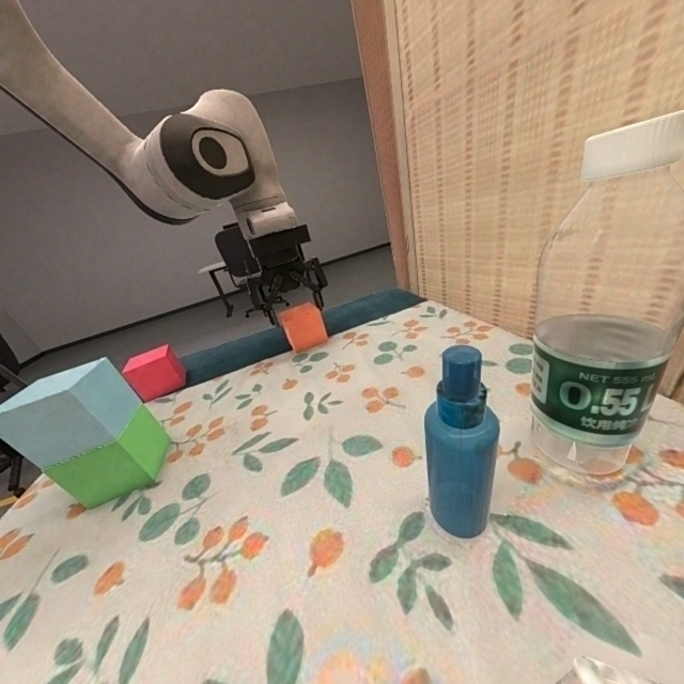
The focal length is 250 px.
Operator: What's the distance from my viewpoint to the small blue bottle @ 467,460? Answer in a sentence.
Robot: Measured from the camera, the small blue bottle @ 467,460 is 13.8cm away.
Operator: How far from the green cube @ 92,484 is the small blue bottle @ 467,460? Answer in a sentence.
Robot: The green cube @ 92,484 lies at a distance from the small blue bottle @ 467,460 of about 37.4cm.
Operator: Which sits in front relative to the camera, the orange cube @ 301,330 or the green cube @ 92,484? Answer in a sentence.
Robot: Out of the orange cube @ 301,330 and the green cube @ 92,484, closest to the camera is the green cube.
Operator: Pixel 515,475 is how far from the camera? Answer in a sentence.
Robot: The depth of pixel 515,475 is 20.3cm.
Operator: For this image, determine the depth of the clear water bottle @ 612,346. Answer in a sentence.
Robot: The estimated depth of the clear water bottle @ 612,346 from the camera is 13.4cm.
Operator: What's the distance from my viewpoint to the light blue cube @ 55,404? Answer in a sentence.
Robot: The depth of the light blue cube @ 55,404 is 22.8cm.
